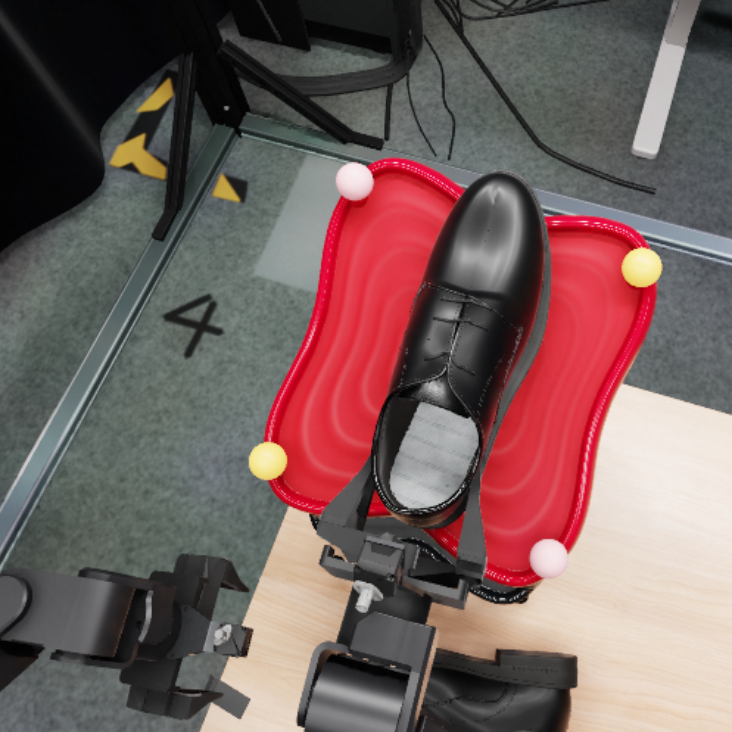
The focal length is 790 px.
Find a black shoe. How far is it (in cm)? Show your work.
Location: (457, 405)
Edges: (404, 522), (527, 182)
Size in pixels = √((527 − 404)² + (522 − 182)²) = 362 px
Actual size ≈ 27.1 cm
Distance from the camera = focal length × actual size ÷ size in pixels = 790 × 27.1 ÷ 362 = 59.1 cm
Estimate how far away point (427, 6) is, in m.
2.178
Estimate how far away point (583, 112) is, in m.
2.047
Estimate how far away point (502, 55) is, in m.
2.116
